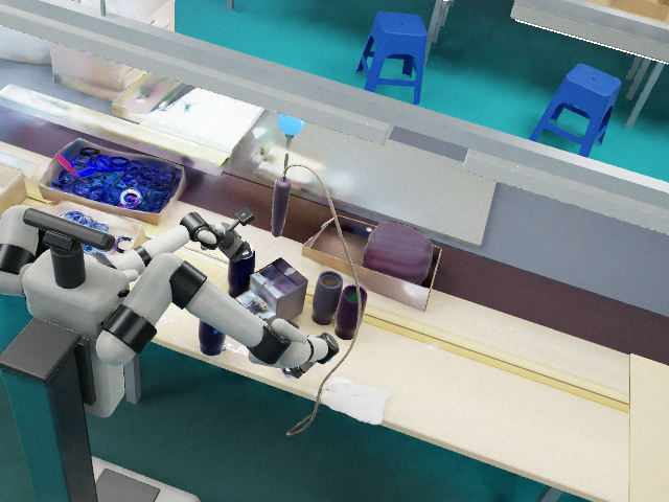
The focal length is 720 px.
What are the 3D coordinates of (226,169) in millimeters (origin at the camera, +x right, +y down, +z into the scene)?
(-405, -303, 2695)

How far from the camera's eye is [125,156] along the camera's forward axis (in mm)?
2574

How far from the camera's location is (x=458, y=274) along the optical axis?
98.14 inches

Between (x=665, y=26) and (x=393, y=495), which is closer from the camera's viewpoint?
(x=665, y=26)

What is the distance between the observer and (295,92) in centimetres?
163.3

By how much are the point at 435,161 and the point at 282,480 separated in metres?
1.37

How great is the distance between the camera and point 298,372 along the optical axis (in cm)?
197.7

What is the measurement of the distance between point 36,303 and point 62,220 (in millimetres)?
221

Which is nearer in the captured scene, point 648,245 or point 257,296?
point 257,296

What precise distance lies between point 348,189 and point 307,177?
161 mm

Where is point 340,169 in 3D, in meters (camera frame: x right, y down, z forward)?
(0.022, -0.311, 2.769)

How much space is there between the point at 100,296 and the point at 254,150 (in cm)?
146.3

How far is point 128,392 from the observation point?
8.963ft

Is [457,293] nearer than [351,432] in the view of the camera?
Yes

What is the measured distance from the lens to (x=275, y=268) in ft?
7.11

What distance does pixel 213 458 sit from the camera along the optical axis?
8.715ft

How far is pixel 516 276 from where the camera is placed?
253.1cm
